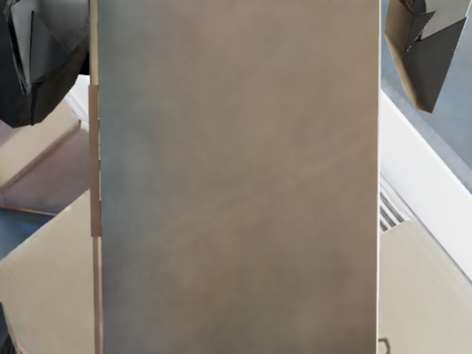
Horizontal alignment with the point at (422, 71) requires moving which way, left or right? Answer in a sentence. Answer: Relative to the gripper, the point at (422, 71) is on the right.
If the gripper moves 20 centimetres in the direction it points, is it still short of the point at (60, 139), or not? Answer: Yes
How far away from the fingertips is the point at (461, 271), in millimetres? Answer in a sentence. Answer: The distance separating the point at (461, 271) from the fingertips is 297 millimetres.
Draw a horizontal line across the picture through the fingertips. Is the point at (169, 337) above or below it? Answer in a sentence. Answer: In the picture, the point at (169, 337) is below the fingertips.
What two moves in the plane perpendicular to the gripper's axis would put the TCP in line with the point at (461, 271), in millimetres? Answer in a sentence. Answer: To line the gripper up with the point at (461, 271) in its own frame, it should move 171 millimetres right and 157 millimetres down.
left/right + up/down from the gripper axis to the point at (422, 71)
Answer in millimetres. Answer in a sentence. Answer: To line the gripper up with the point at (422, 71) in its own frame, it should move 40 millimetres right and 59 millimetres up.
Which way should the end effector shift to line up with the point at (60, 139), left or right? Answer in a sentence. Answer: In the photo, the point at (60, 139) is found to the left of the gripper.
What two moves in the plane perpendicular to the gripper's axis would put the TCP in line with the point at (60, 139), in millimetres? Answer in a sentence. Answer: Aligning the claw with the point at (60, 139) in the gripper's own frame takes 195 millimetres left and 104 millimetres down.
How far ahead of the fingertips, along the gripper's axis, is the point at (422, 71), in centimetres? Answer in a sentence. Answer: Depth-wise, along the approach, the point at (422, 71) lies in front of the fingers by 0.9 centimetres.
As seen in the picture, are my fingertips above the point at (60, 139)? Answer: No.
